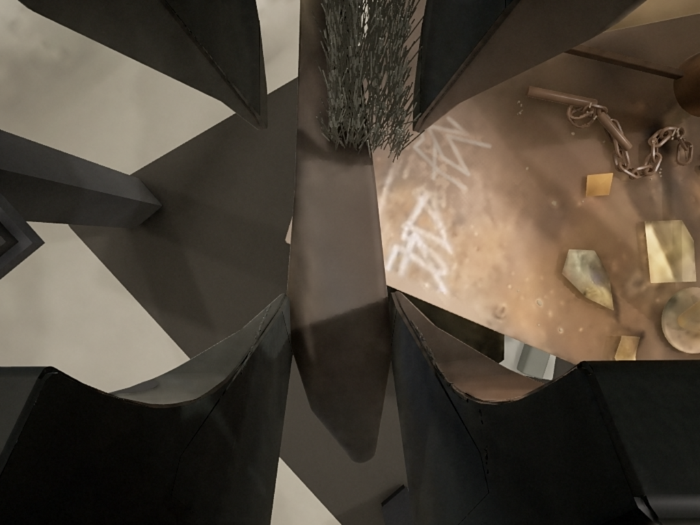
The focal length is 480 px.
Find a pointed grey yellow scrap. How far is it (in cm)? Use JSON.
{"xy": [598, 284], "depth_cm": 29.4}
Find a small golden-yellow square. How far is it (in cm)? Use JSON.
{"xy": [603, 185], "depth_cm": 29.1}
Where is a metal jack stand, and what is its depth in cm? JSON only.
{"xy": [688, 76], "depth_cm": 26.7}
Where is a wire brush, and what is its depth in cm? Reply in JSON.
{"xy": [346, 319], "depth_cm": 14.1}
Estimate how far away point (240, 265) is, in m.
0.726
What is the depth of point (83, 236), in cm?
70.8
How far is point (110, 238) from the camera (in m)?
0.711
